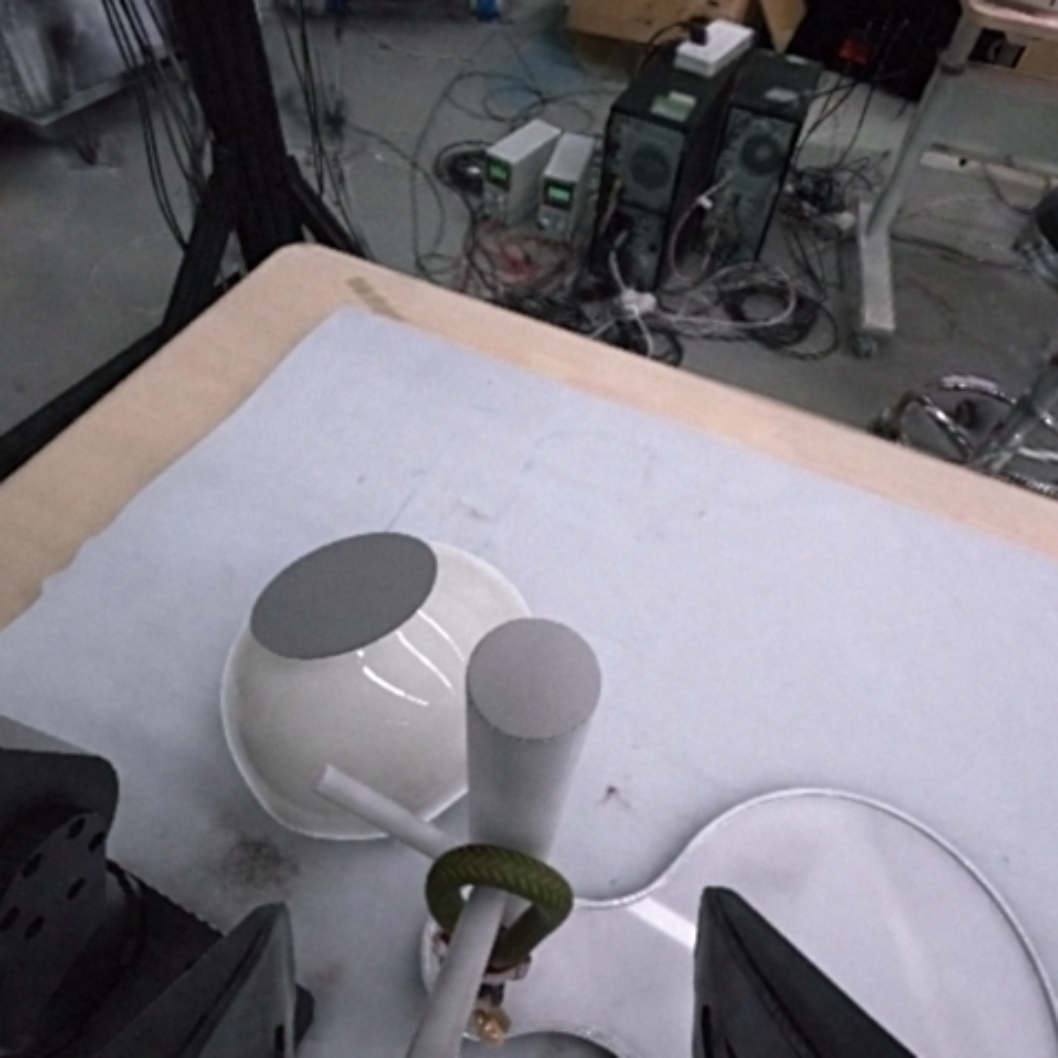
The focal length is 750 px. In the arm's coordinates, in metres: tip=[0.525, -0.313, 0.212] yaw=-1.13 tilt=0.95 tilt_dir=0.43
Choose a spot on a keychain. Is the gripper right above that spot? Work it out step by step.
Keychain: at (482, 864)
Going straight down, the gripper lands at: (478, 1046)
Error right in the picture ≈ -0.001 m
Error up in the picture ≈ 0.021 m
Picture right, in the arm's axes = (cos(yaw), sin(yaw)) = (cos(-1.13), sin(-1.13)) = (0.427, -0.904)
Picture up, in the arm's axes = (-sin(yaw), cos(yaw)) = (0.904, 0.427)
Move = error right × picture right + error up × picture up = -0.001 × (0.427, -0.904) + 0.021 × (0.904, 0.427) = (0.019, 0.010) m
Target = tip + move = (0.525, -0.313) + (0.019, 0.010) = (0.544, -0.303) m
Length of the move = √(0.019² + 0.010²) = 0.021 m
Lined up (within 0.02 m)? 0.021 ≥ 0.02, so no
